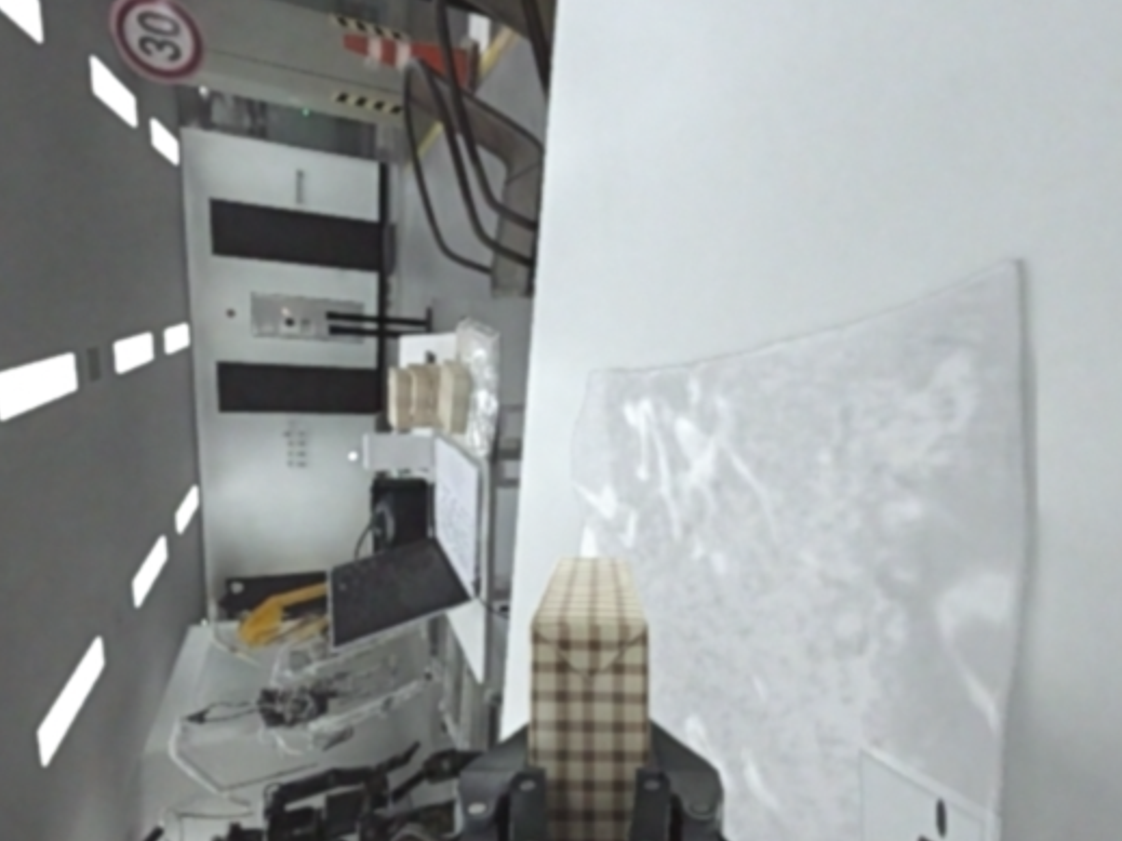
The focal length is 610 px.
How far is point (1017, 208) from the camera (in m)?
0.126
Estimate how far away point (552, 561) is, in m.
0.390
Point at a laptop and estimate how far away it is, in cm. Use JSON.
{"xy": [435, 567], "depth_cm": 117.4}
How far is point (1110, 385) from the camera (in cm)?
11.1
